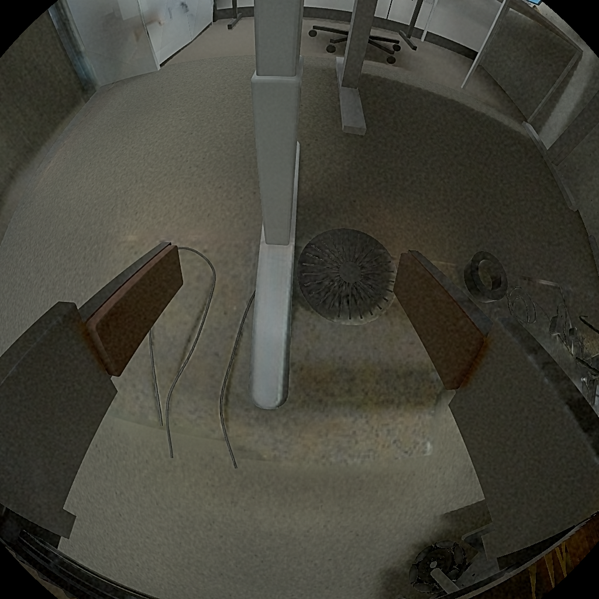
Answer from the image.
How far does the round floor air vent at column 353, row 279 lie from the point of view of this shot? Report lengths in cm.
53 cm, roughly.
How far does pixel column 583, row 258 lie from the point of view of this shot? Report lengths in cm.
66 cm, roughly.
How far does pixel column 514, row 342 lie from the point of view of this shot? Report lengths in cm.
3 cm, roughly.
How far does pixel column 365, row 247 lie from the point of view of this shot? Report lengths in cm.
56 cm, roughly.
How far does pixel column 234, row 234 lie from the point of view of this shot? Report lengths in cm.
57 cm, roughly.
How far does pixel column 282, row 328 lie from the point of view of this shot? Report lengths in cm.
48 cm, roughly.
